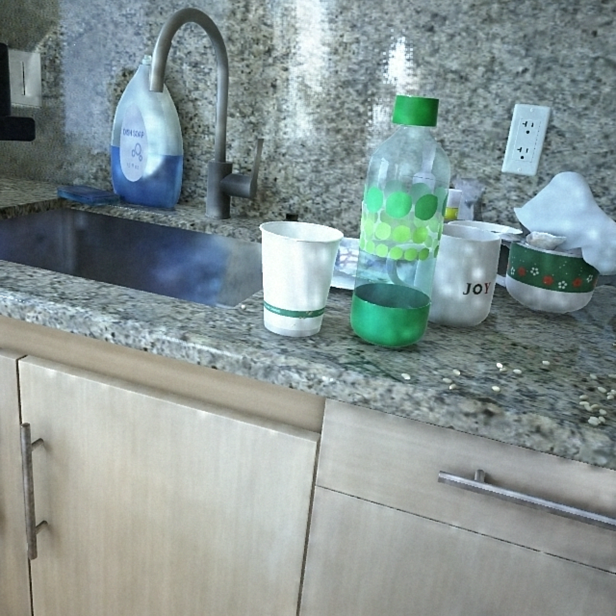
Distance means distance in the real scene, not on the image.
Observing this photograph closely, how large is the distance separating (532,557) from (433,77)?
778mm

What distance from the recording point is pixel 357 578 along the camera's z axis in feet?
2.230

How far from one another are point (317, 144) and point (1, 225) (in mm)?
585

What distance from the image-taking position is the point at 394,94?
1080 mm

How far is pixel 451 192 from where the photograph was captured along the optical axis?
3.400 ft

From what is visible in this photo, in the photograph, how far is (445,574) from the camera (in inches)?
25.23

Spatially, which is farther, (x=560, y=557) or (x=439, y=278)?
(x=439, y=278)

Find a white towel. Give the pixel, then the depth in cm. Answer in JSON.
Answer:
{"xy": [566, 204], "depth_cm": 77.7}

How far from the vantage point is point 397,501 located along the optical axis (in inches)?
25.00

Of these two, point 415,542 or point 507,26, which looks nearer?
point 415,542

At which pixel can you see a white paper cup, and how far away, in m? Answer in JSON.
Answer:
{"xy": [299, 245], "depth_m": 0.613}

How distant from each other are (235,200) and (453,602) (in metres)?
0.840

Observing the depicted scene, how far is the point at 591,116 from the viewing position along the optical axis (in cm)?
99.0

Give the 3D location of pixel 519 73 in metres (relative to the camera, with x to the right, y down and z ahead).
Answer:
(0.344, -0.382, 1.007)

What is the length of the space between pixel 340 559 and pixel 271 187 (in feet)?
2.421

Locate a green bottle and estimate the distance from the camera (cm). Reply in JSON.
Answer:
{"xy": [399, 198], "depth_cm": 58.8}

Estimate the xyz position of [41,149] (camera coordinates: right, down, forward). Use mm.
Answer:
(-580, -345, 1348)

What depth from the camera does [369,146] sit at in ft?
3.671

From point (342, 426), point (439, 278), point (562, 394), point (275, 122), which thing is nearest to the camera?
point (562, 394)

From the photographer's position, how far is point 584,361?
0.674 m

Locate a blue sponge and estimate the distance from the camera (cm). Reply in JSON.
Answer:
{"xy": [83, 192], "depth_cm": 120.2}
